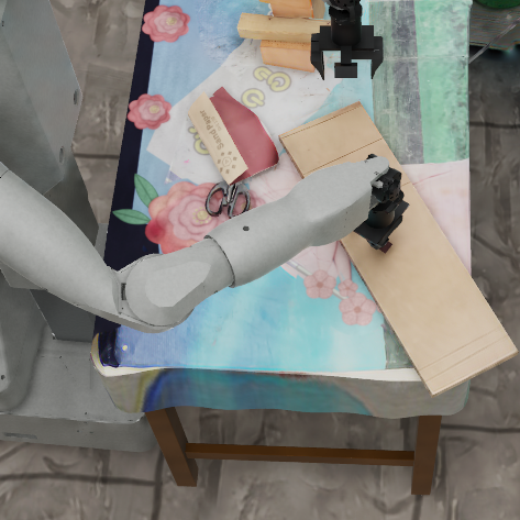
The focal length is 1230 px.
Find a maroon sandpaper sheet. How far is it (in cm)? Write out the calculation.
Position in the image: (240, 161)
Endpoints: (205, 147), (258, 117)
Apparent size = sqrt((258 - 205)^2 + (147 - 117)^2) = 61 px
True size: about 12.7 cm
Depth = focal length * true size / apparent size = 1230 * 12.7 / 61 = 256.1 cm
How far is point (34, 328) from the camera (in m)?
2.762
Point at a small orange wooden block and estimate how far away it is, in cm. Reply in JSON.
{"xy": [292, 48], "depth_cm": 245.9}
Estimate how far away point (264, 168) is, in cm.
238.1
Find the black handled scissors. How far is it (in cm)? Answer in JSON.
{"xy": [235, 192], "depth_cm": 235.8}
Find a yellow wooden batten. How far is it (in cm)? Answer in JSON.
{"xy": [250, 26], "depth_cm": 245.3}
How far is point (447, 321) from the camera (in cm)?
224.8
